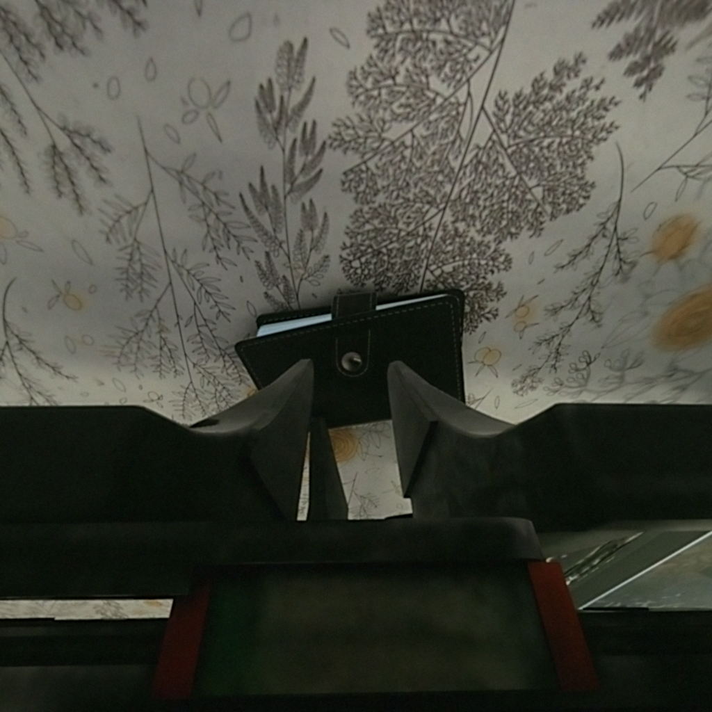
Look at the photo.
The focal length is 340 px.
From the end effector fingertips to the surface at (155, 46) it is 12.5 cm.
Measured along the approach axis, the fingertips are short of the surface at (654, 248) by 4.4 cm.
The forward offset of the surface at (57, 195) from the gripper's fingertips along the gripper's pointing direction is 5.1 cm.
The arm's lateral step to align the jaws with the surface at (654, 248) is 14.0 cm right.
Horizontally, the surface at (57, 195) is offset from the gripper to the left.
